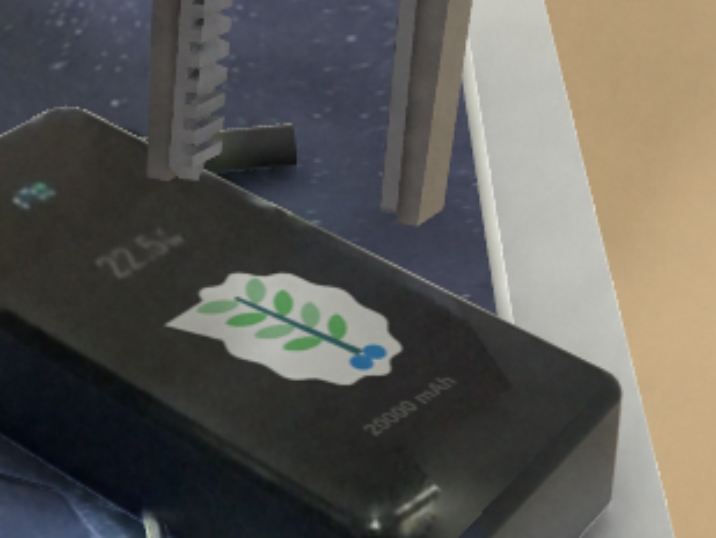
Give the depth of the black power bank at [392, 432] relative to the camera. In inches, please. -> I'd say 24.5 inches.
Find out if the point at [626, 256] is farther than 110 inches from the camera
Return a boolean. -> false
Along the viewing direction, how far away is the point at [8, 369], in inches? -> Depth: 25.8 inches.
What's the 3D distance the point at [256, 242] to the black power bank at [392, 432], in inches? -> About 2.7 inches, straight-line.
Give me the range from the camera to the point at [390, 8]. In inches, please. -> I'd say 32.5 inches.
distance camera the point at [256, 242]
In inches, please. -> I'd estimate 26.6 inches.
